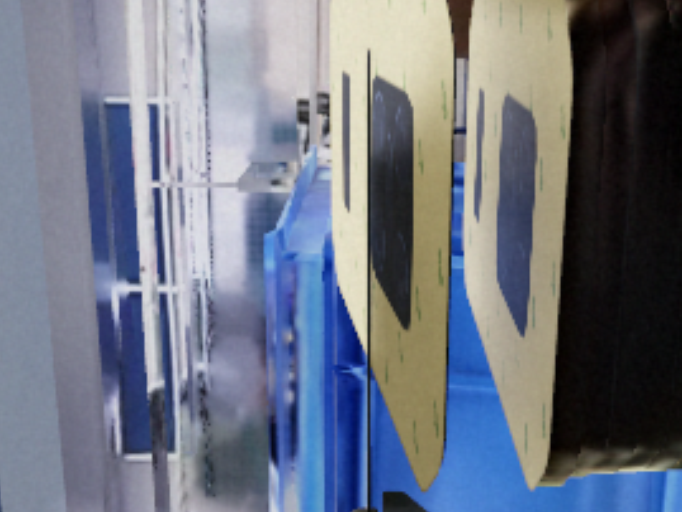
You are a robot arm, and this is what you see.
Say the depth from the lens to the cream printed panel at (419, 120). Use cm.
Approximately 14.9 cm
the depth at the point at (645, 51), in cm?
Approximately 13.4 cm
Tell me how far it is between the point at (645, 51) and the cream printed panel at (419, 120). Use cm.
Approximately 3.6 cm
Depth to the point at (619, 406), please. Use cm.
Approximately 14.8 cm
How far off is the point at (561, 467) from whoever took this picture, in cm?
Approximately 15.4 cm
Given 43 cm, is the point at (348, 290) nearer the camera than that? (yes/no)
Yes
